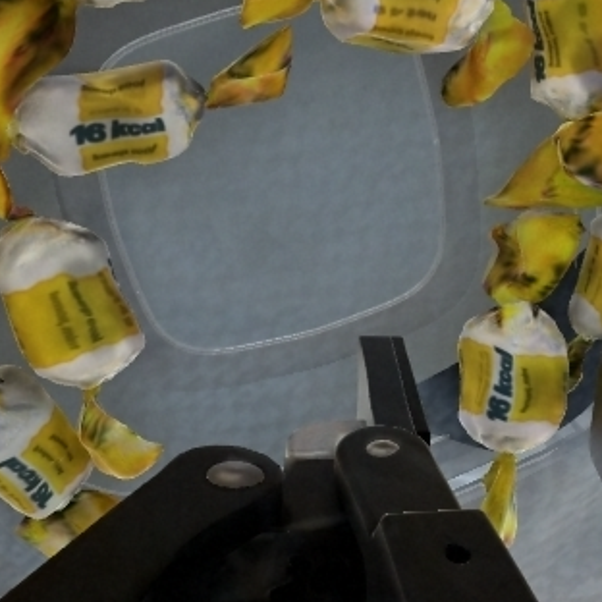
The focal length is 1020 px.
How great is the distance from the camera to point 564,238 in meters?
0.173

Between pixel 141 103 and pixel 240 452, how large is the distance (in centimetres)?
5.1

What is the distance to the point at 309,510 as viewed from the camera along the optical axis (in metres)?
0.123

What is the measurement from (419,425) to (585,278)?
58 millimetres

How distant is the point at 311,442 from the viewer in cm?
13.8

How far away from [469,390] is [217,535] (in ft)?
0.257

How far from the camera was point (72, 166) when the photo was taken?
0.144m

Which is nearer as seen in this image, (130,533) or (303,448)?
(130,533)

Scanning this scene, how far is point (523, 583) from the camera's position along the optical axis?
3.60 inches

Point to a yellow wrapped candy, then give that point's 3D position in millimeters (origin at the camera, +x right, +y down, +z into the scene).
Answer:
[512, 371], at (36, 12, 171)

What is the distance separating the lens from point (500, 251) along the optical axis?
7.08 inches

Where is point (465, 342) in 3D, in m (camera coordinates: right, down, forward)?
(0.029, 0.007, 0.179)

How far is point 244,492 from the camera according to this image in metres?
0.116

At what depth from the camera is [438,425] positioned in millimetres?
188

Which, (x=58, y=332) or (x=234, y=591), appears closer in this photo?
(x=234, y=591)

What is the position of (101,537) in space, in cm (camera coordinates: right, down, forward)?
(-2.1, 2.5, 10.7)

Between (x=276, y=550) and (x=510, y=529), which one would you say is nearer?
(x=276, y=550)
